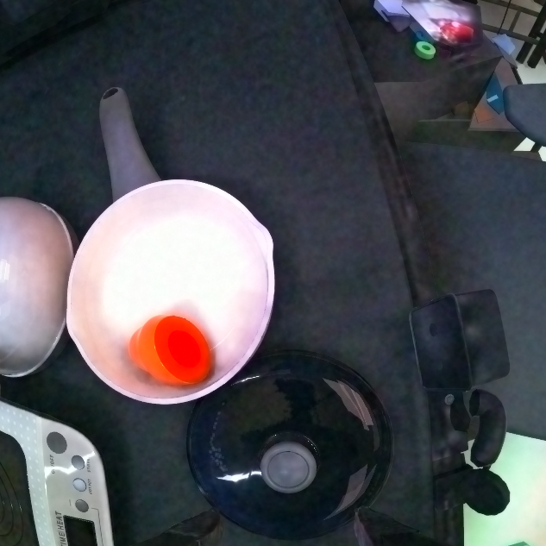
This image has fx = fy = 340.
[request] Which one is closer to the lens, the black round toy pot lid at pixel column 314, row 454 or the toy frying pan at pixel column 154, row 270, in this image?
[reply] the black round toy pot lid
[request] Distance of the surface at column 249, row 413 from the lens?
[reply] 0.162 m
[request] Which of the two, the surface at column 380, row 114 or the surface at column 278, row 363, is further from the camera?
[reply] the surface at column 380, row 114
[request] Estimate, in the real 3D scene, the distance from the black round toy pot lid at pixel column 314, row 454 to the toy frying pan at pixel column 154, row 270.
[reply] 0.136 m
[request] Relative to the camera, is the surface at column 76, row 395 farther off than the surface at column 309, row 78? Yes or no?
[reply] no
